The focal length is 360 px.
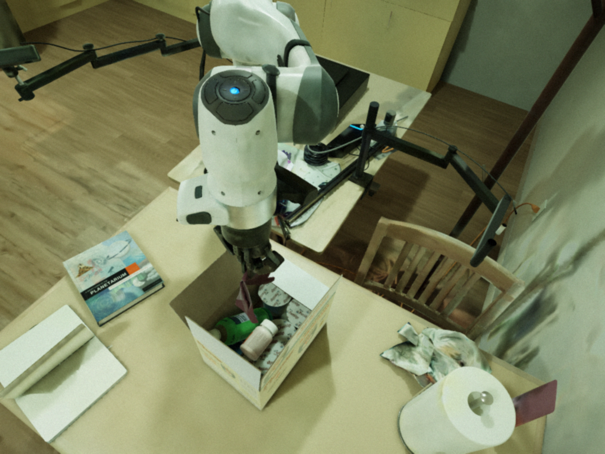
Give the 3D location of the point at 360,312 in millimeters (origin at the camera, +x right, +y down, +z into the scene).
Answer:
(172, 255, 1081)

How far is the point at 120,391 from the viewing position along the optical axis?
0.90 metres

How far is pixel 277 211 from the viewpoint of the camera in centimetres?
132.8

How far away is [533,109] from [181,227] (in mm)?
1131

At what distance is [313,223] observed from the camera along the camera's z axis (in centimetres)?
132.4

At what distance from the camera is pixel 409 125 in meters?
1.74

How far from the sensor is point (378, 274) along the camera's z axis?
2064mm

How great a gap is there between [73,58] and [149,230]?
1.781ft

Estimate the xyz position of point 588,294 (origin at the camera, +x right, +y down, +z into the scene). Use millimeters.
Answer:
(836, 196, 1057)

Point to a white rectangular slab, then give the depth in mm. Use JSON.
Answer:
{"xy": [57, 390], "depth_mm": 880}

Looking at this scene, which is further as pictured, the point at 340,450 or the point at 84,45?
the point at 84,45

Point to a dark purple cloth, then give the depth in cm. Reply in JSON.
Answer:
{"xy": [244, 295], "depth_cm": 67.8}

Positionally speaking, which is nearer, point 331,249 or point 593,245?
point 593,245

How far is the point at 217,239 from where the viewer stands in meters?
1.21

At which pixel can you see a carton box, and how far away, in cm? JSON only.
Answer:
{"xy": [200, 305], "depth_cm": 82.1}

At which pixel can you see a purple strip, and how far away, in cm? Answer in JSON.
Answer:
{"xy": [542, 402], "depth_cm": 73.5}

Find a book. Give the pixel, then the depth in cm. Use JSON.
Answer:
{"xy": [108, 283], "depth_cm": 104.5}

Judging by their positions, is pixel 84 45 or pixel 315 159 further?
pixel 315 159

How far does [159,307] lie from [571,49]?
4.194ft

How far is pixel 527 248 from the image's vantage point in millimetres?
1764

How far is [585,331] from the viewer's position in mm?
982

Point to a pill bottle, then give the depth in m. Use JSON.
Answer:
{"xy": [249, 347], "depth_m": 0.844}

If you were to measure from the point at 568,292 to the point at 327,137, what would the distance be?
1075 mm
